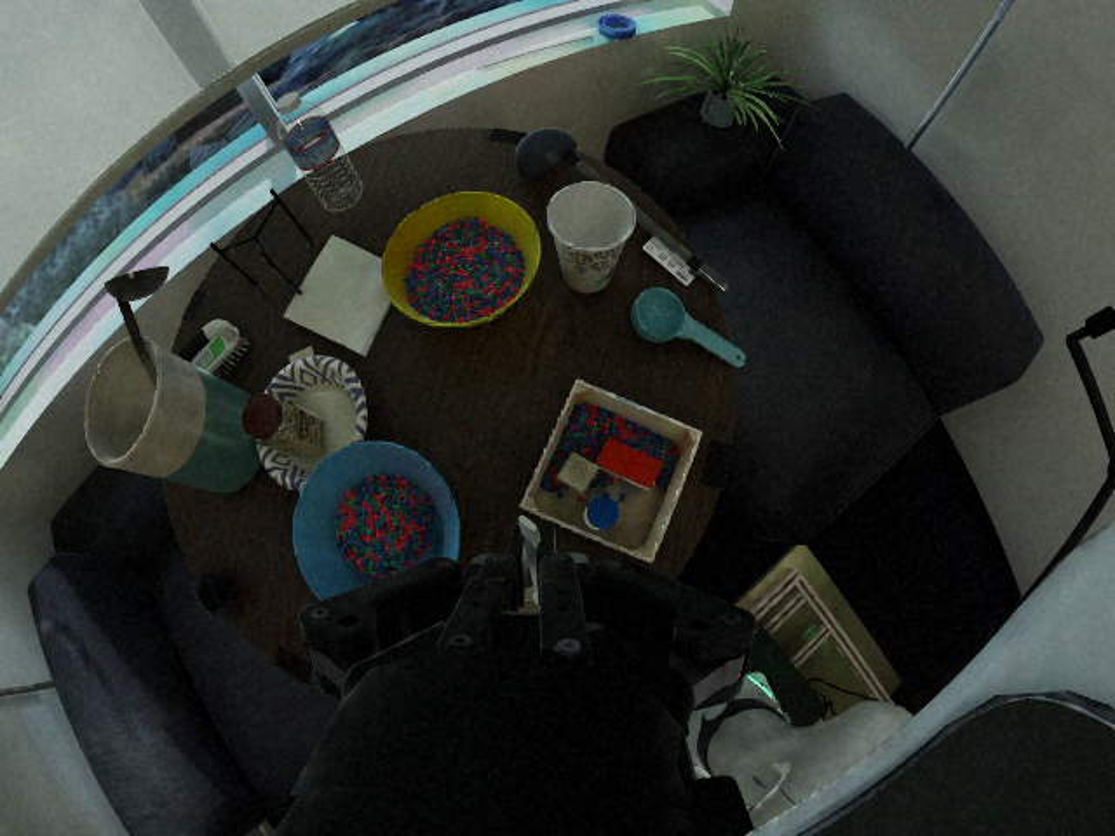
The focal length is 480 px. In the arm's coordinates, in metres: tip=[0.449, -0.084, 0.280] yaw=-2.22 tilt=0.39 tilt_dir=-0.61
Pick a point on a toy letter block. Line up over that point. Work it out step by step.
Toy letter block: at (575, 467)
Spot straight below the gripper: (552, 538)
Offset right in the picture ≈ 0.023 m
Offset up in the picture ≈ 0.068 m
Picture right, in the arm's axes = (cos(yaw), sin(yaw)) = (cos(-2.22), sin(-2.22)) = (-0.605, -0.797)
Picture up, in the arm's axes = (-sin(yaw), cos(yaw)) = (0.797, -0.605)
Move = offset right * picture right + offset up * picture up = 0.023 * (-0.605, -0.797) + 0.068 * (0.797, -0.605) = (0.040, -0.059) m
Goal = tip + move = (0.449, -0.084) + (0.040, -0.059) = (0.489, -0.143) m
Distance to move = sqrt(0.040^2 + (-0.059)^2) = 0.071 m
Already lined up (within 0.02 m)? 0.071 >= 0.02, so no
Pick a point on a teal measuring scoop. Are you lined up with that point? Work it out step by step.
Teal measuring scoop: at (650, 309)
Spot straight below the gripper: (552, 538)
Offset right in the picture ≈ 0.111 m
Offset up in the picture ≈ 0.250 m
Picture right, in the arm's axes = (cos(yaw), sin(yaw)) = (cos(-2.22), sin(-2.22)) = (-0.605, -0.797)
Picture up, in the arm's axes = (-sin(yaw), cos(yaw)) = (0.797, -0.605)
Move = offset right * picture right + offset up * picture up = 0.111 * (-0.605, -0.797) + 0.250 * (0.797, -0.605) = (0.132, -0.240) m
Goal = tip + move = (0.449, -0.084) + (0.132, -0.240) = (0.581, -0.324) m
Distance to move = sqrt(0.132^2 + (-0.240)^2) = 0.274 m
Lined up (within 0.02 m)? 0.274 >= 0.02, so no
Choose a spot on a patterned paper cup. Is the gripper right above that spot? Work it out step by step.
Patterned paper cup: at (603, 216)
Spot straight below the gripper: (552, 538)
Offset right in the picture ≈ 0.057 m
Offset up in the picture ≈ 0.333 m
Picture right, in the arm's axes = (cos(yaw), sin(yaw)) = (cos(-2.22), sin(-2.22)) = (-0.605, -0.797)
Picture up, in the arm's axes = (-sin(yaw), cos(yaw)) = (0.797, -0.605)
Move = offset right * picture right + offset up * picture up = 0.057 * (-0.605, -0.797) + 0.333 * (0.797, -0.605) = (0.231, -0.247) m
Goal = tip + move = (0.449, -0.084) + (0.231, -0.247) = (0.680, -0.331) m
Distance to move = sqrt(0.231^2 + (-0.247)^2) = 0.338 m
Lined up (within 0.02 m)? 0.338 >= 0.02, so no
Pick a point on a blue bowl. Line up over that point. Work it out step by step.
Blue bowl: at (310, 526)
Spot straight below the gripper: (552, 538)
Offset right in the picture ≈ -0.245 m
Offset up in the picture ≈ 0.002 m
Picture right, in the arm's axes = (cos(yaw), sin(yaw)) = (cos(-2.22), sin(-2.22)) = (-0.605, -0.797)
Picture up, in the arm's axes = (-sin(yaw), cos(yaw)) = (0.797, -0.605)
Move = offset right * picture right + offset up * picture up = -0.245 * (-0.605, -0.797) + 0.002 * (0.797, -0.605) = (0.150, 0.194) m
Goal = tip + move = (0.449, -0.084) + (0.150, 0.194) = (0.599, 0.110) m
Distance to move = sqrt(0.150^2 + 0.194^2) = 0.245 m
Already lined up (within 0.02 m)? 0.245 >= 0.02, so no
